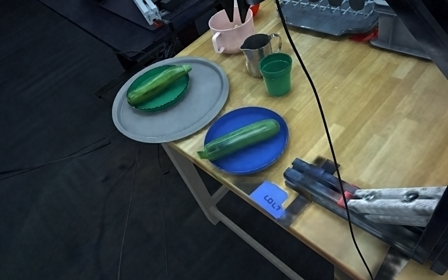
> Let me know whether the green cup at pixel [280, 81] exceeds 3 cm in width. Answer yes or no.
Yes
> What's the real length of the green cup at pixel [280, 81], longest dimension? Tell me briefly.
10.1 cm end to end.
> What's the camera depth reading for the green cup at pixel [280, 81]? Tell me briefly.
Approximately 72.3 cm.
> How much distance separates the camera from the metal jug at pixel [252, 48]? Tell me briefly.
Close to 84.3 cm.
